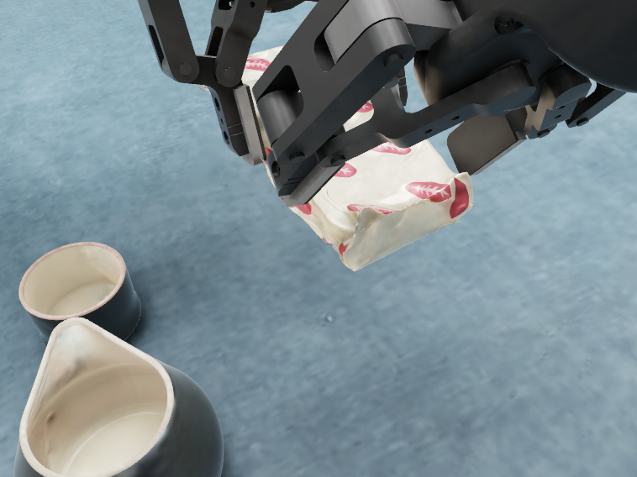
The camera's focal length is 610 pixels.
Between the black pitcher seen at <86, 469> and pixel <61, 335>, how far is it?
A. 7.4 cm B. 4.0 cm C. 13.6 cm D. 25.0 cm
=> A. 7.4 cm
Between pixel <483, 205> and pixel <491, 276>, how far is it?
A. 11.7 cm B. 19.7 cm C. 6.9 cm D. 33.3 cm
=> C. 6.9 cm
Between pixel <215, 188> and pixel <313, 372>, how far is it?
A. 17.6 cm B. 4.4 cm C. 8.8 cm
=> A. 17.6 cm
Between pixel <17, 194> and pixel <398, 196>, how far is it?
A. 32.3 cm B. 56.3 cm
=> A. 32.3 cm
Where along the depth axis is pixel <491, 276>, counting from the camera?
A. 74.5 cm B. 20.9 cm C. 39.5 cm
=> C. 39.5 cm
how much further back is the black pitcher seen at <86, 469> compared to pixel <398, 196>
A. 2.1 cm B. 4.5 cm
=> B. 4.5 cm
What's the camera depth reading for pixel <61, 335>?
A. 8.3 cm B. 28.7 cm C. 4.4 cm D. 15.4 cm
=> B. 28.7 cm
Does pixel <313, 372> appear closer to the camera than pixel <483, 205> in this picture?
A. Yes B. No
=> A. Yes
